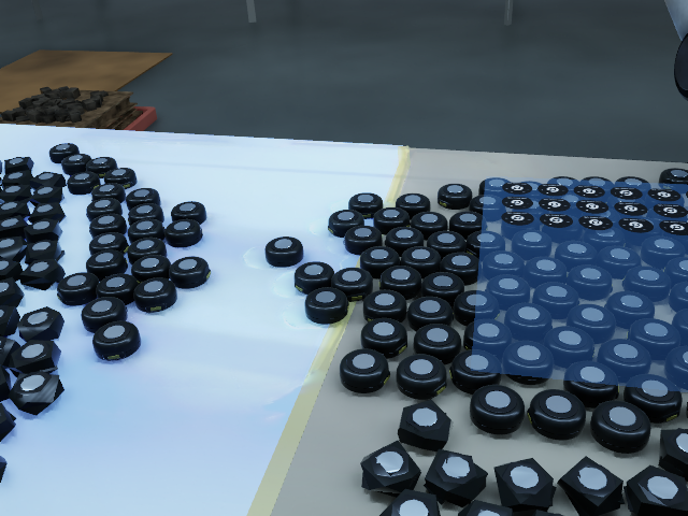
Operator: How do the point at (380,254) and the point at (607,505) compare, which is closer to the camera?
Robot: The point at (607,505) is closest.
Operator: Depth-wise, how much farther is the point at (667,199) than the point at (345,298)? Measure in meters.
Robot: About 0.085 m.
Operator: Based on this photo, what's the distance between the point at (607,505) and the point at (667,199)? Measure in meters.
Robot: Roughly 0.310 m.
